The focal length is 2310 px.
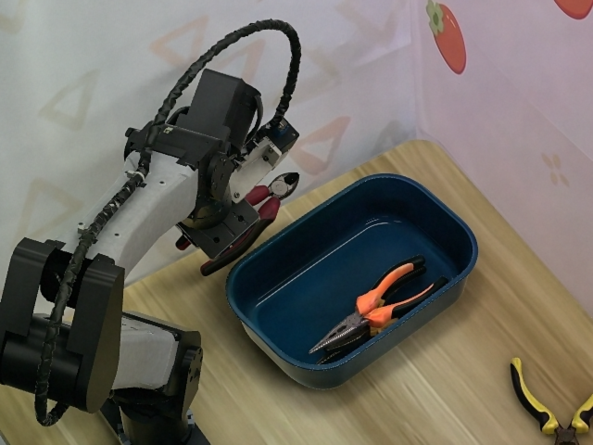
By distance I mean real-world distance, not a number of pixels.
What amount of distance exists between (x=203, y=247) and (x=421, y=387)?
260 mm

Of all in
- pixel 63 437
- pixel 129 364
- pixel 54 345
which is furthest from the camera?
pixel 63 437

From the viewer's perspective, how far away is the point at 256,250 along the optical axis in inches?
90.58

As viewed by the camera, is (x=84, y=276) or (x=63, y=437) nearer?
(x=84, y=276)

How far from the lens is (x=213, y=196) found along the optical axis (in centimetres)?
207.5

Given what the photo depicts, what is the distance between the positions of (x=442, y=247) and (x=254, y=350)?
0.222 meters

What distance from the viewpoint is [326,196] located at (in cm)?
241.6

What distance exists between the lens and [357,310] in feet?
7.478

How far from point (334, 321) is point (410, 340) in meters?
0.078

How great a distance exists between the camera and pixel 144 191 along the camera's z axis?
6.450 feet

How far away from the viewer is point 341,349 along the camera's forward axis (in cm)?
226.9

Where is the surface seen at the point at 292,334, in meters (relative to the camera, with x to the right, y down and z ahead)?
(-0.004, 0.112, 2.308)

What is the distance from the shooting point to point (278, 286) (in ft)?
7.684

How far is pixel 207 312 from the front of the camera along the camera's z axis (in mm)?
2332

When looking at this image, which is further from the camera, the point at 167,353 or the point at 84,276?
the point at 167,353

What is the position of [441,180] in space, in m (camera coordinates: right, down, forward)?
(0.152, -0.044, 2.423)

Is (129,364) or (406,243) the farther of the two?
(406,243)

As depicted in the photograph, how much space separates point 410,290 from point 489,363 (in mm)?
116

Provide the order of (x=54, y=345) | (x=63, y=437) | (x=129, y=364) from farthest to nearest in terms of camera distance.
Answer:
(x=63, y=437) → (x=129, y=364) → (x=54, y=345)

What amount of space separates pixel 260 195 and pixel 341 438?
26.2 centimetres

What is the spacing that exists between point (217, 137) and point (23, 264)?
0.292m

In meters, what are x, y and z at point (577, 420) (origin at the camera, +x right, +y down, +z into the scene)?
(0.270, 0.190, 2.219)

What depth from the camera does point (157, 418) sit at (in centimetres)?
216.8
